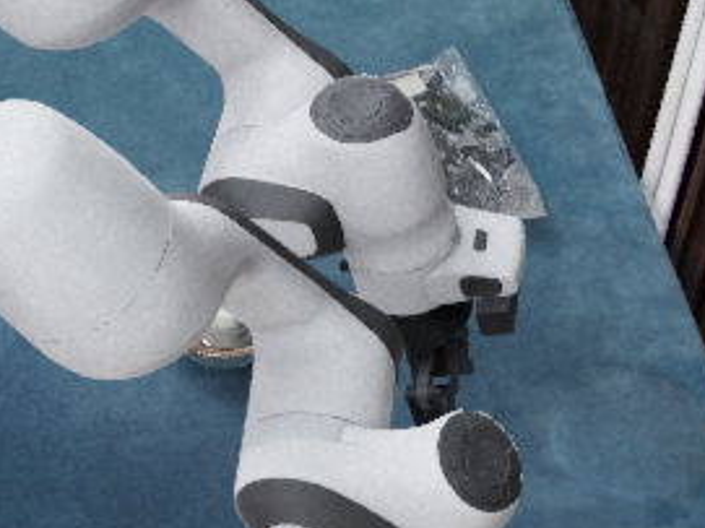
### What is the true 3D distance from the point at (485, 370) to the point at (555, 97)?
0.38 m

### Tell me the distance from the camera to the point at (555, 97).
2.08 m

### What's the extra depth of the point at (485, 370) beyond the point at (394, 334)?
0.48 m

### If I'm looking through this camera, how far away is the point at (360, 308)?
1.33 m

### Is the point at (357, 159) or is the point at (141, 438) the farther one from the camera?
the point at (141, 438)

### Depth reading at the point at (425, 365)?
1.52 m

